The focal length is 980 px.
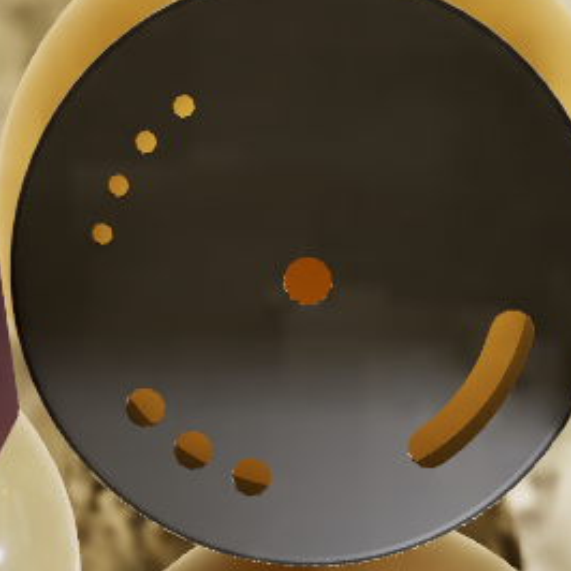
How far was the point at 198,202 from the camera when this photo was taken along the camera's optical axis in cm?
6.5

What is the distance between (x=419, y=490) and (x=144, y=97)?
32 mm

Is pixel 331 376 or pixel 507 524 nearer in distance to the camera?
pixel 331 376

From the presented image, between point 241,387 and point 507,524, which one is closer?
point 241,387

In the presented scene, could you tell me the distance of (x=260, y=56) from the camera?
64 millimetres

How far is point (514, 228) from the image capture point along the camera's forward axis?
0.212 ft

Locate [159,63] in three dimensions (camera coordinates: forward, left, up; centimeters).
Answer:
(6.4, 0.8, 1.5)

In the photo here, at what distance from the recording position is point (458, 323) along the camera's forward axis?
6.6 centimetres

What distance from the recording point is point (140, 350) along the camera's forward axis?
0.218 feet

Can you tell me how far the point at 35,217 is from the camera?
0.07 metres

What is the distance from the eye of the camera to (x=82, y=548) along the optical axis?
0.17m

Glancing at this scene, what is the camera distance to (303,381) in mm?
66

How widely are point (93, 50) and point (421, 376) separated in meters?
0.05

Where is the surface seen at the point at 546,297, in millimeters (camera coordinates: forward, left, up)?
(65, -17, -1)

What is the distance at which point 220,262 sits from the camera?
0.07 m

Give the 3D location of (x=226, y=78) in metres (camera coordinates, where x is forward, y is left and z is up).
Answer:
(0.064, 0.004, 0.014)

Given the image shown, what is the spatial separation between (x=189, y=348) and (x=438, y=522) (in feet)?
0.07
